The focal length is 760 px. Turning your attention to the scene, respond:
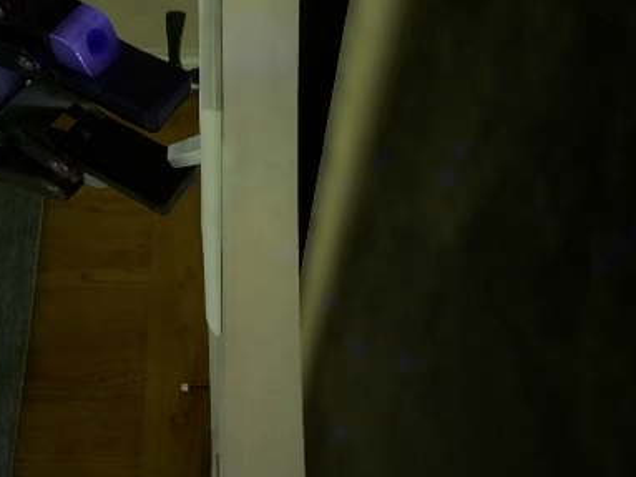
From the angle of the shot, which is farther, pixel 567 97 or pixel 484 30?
pixel 484 30

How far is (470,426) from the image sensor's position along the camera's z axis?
362mm

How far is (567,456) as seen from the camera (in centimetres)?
26.6

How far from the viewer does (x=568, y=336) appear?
0.262 metres

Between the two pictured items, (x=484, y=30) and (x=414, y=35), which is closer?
(x=484, y=30)

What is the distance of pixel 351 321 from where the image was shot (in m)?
0.666

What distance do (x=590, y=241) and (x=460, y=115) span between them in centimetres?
13.3

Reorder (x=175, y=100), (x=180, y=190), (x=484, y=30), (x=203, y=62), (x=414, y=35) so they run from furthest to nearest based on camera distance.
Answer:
(x=414, y=35)
(x=484, y=30)
(x=180, y=190)
(x=175, y=100)
(x=203, y=62)

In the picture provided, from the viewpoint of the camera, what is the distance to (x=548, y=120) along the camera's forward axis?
27.1 centimetres

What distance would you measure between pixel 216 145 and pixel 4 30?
0.089m

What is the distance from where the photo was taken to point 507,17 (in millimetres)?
305

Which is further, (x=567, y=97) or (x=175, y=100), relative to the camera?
(x=567, y=97)

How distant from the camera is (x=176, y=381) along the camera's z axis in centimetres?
159.4

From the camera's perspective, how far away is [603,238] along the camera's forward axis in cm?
23.7

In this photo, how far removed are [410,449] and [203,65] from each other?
33.7 cm

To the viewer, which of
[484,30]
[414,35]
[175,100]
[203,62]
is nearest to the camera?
[203,62]

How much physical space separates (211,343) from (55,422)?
598 millimetres

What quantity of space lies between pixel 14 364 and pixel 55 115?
1443 millimetres

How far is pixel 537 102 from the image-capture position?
0.280 meters

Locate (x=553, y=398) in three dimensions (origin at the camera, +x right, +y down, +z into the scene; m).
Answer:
(0.080, 0.054, 0.275)

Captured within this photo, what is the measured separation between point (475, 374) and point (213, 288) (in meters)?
0.150

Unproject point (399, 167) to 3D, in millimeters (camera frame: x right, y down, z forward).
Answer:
(50, -45, 485)

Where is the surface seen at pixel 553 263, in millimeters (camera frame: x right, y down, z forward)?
(80, 8, 271)
